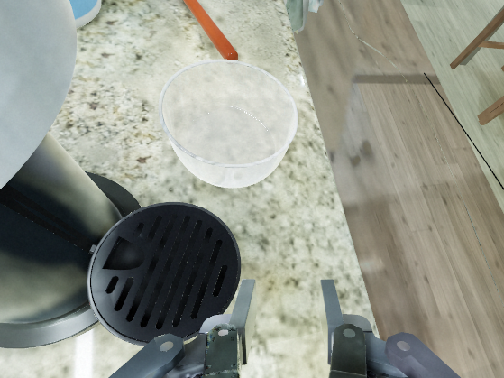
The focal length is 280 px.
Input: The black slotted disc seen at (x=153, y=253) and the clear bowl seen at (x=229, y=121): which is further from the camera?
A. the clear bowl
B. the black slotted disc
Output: A
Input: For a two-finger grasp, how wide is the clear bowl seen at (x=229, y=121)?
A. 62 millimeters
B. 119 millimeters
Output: B
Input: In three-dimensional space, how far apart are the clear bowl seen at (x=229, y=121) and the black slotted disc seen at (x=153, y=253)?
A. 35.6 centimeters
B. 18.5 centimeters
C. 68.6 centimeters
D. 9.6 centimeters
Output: B
